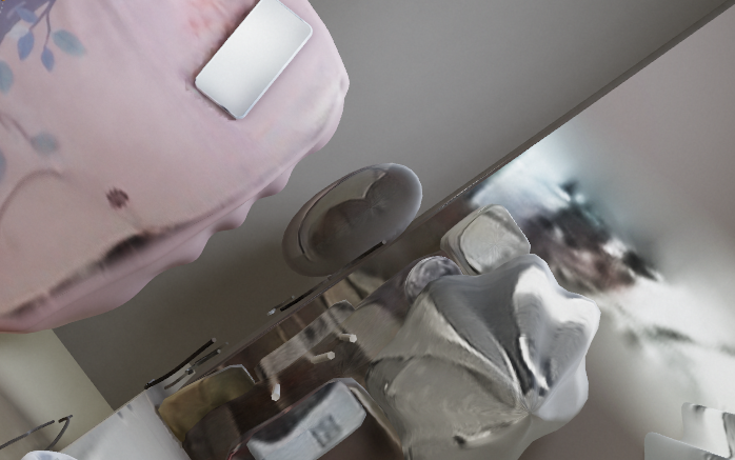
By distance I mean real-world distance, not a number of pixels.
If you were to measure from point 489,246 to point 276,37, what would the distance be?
397 mm

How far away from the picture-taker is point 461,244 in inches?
44.70

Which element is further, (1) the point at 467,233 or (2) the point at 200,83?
(2) the point at 200,83

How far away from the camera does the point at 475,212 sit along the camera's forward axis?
1183mm

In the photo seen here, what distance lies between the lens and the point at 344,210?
3.954 ft

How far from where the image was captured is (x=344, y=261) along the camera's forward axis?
1.273 metres

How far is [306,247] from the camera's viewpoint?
1271 mm

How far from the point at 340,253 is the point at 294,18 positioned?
0.313m

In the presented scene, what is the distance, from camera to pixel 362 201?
1.199m

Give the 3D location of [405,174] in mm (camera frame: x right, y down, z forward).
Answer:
(51, -73, 1261)

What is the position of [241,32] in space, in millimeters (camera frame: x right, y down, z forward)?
(-162, -256, 1254)

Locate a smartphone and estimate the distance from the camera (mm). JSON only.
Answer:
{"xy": [256, 34], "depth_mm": 1256}

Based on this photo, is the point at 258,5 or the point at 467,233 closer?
the point at 467,233

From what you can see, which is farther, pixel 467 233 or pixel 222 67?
pixel 222 67

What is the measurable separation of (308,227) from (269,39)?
0.250 metres

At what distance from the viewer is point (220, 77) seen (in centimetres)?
124.8

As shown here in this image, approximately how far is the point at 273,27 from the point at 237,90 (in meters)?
0.095

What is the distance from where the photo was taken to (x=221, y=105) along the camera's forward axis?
1245 millimetres
